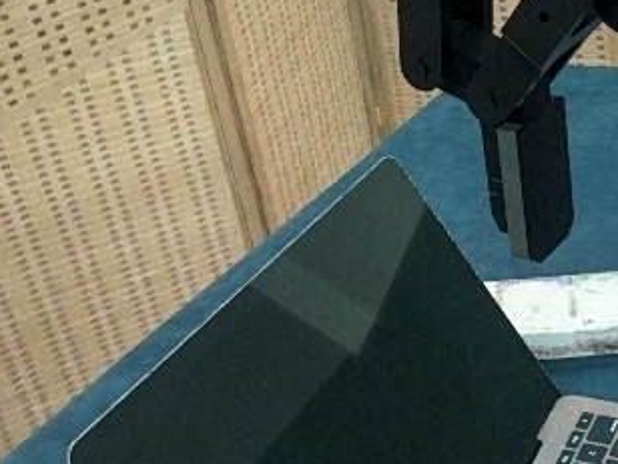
Query: What's the camera depth reading for the long white box seen at x=614, y=324? Say it as you would aloud.
Result: Twenty-eight inches.
Query: Work out how far the surface at x=518, y=55 is from the camera's viewpoint. Say it as you would aloud.
Result: Nine inches.
Query: how far apart the surface at x=97, y=217 and the surface at x=340, y=3
Say it as you would aloud.
Result: Twenty-six inches.
Query: What's the range from the camera to the surface at x=175, y=23? Say it as you would aloud.
Result: Fifty-three inches.
Query: Camera-to-surface at x=97, y=217 range? Say it as you would aloud.
Result: Fifty-three inches.
Query: Which is more close to camera, the surface at x=496, y=67 or the surface at x=422, y=326?
Result: The surface at x=496, y=67.
